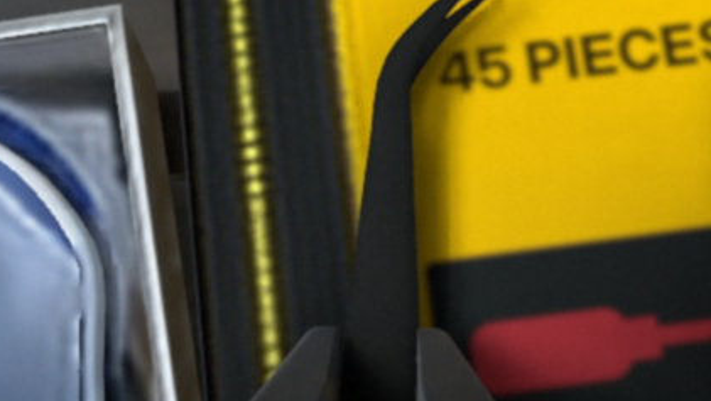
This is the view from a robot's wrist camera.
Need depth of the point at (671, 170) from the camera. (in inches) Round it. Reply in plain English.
The z-distance from the camera to the point at (671, 170) is 5 in.
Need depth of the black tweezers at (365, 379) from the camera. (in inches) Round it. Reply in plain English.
The z-distance from the camera to the black tweezers at (365, 379) is 4 in.
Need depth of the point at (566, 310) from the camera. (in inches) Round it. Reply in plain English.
The z-distance from the camera to the point at (566, 310) is 5 in.
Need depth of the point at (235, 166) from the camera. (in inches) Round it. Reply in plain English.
The z-distance from the camera to the point at (235, 166) is 5 in.
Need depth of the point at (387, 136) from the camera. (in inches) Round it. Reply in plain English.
The z-distance from the camera to the point at (387, 136) is 4 in.
